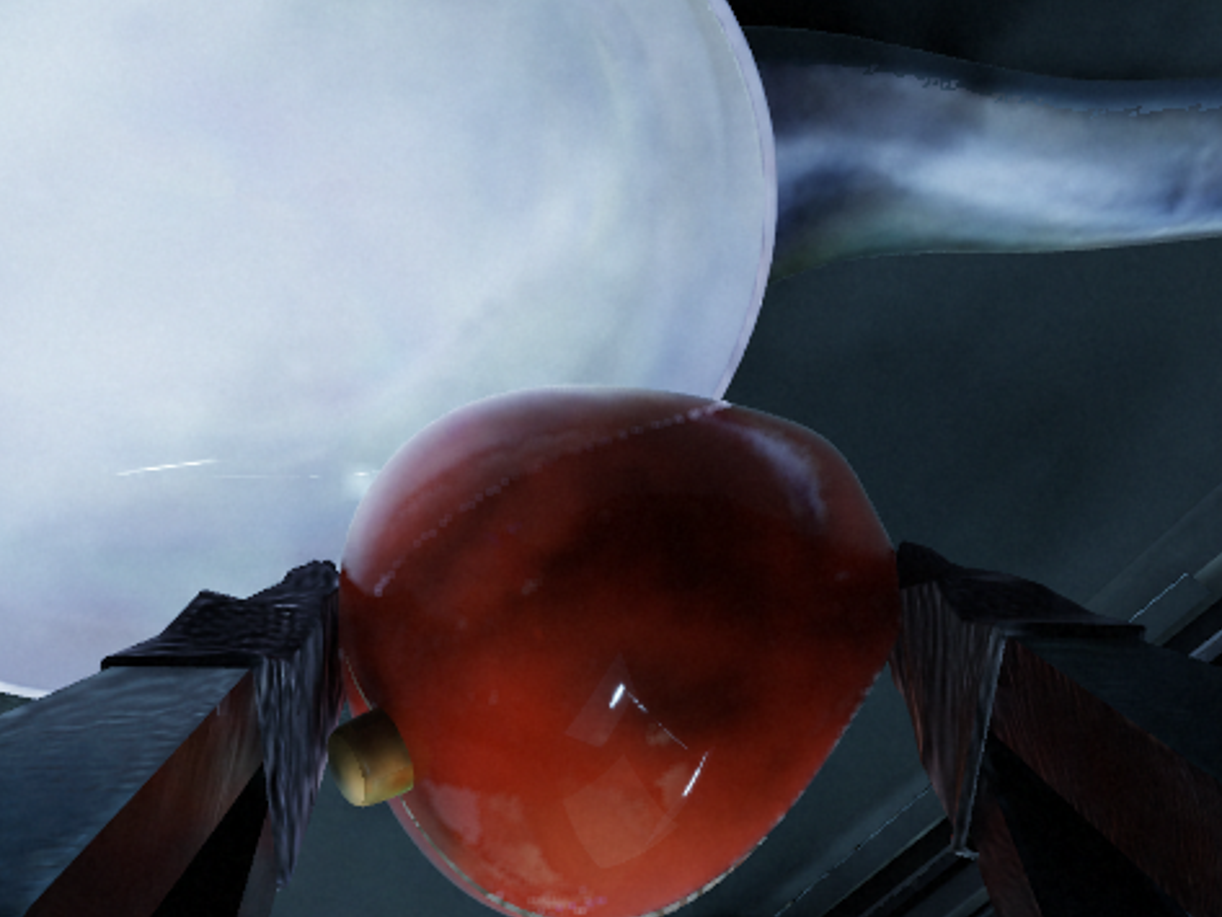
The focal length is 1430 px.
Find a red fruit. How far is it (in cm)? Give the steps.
Position in the image: (621, 554)
Opposite edges: (447, 856), (739, 405)
Size in the image = sqrt((739 - 447)^2 + (856 - 405)^2) = 537 px
True size: about 4.9 cm
Depth = focal length * true size / size in the image = 1430 * 4.9 / 537 = 13.0 cm
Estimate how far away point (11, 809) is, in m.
0.09
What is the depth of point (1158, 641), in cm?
33.2
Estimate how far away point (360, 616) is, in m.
0.13
